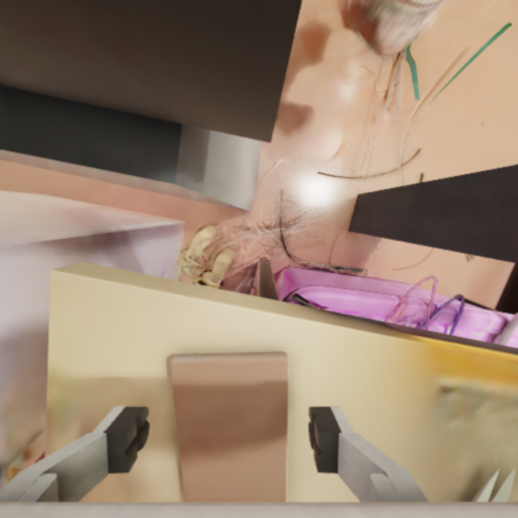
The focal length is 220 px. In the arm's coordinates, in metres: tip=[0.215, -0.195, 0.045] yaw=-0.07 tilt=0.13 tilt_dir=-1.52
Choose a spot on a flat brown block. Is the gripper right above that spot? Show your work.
Flat brown block: at (238, 406)
Where the gripper would land: (233, 380)
Gap right in the picture: about 0.002 m
Gap up in the picture: about -0.018 m
Picture right, in the arm's axes = (cos(yaw), sin(yaw)) = (cos(-0.07), sin(-0.07)) = (0.998, -0.070)
Picture up, in the arm's axes = (-sin(yaw), cos(yaw)) = (0.070, 0.998)
Move = gap right * picture right + gap up * picture up = 0.002 * (0.998, -0.070) + (-0.018) * (0.070, 0.998) = (0.001, -0.018) m
New position = tip + move = (0.215, -0.195) + (0.001, -0.018) = (0.216, -0.213) m
Distance to move = sqrt(0.001^2 + (-0.018)^2) = 0.018 m
Lined up (within 0.02 m)? 0.018 < 0.02, so yes
